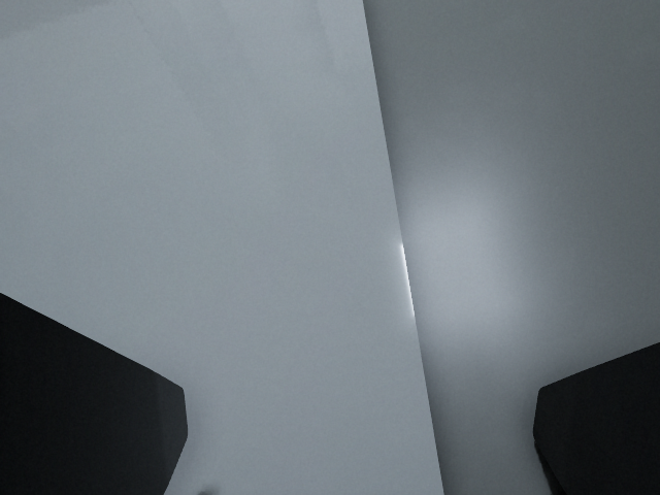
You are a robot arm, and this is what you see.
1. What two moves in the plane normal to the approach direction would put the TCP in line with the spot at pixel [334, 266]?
That's 0.005 meters to the left and 0.016 meters up.
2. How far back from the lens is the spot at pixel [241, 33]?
Estimated at 0.224 meters.
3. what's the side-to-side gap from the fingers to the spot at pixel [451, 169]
From here, 0.031 meters to the right.
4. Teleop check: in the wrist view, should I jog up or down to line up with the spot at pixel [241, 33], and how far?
0.085 meters up in the wrist view.
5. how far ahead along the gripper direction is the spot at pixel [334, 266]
0.041 meters more.
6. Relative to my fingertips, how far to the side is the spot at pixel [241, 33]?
Estimate: 0.046 meters to the left.
